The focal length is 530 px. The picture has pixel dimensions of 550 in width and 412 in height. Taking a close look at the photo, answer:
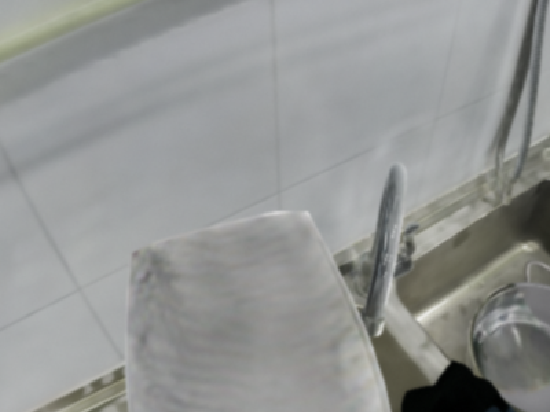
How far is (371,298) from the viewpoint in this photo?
1.525ft

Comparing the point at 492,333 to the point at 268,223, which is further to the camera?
the point at 492,333

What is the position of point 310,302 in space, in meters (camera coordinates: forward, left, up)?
(0.090, -0.006, -0.017)

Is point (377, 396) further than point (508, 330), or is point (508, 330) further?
point (508, 330)

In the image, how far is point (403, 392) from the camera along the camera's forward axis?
2.445 feet

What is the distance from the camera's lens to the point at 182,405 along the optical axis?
0.283 ft

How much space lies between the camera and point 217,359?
88 millimetres

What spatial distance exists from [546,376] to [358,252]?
44.2 cm

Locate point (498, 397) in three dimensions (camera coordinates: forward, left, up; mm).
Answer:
(625, -295, -246)

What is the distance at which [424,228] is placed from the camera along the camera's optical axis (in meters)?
0.835

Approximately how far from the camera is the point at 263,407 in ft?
0.278

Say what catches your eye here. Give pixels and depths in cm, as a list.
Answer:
- steel pot (532, 365): 86.6 cm
- black cloth (448, 403): 62.7 cm
- metal shower hose (534, 63): 63.0 cm
- chrome tap spout (388, 225): 46.3 cm

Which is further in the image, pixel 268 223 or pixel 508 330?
pixel 508 330

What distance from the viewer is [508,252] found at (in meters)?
1.015

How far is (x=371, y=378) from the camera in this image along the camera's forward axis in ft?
0.283

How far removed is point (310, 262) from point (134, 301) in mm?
33

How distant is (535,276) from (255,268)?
105.6 centimetres

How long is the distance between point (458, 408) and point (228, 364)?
0.627 metres
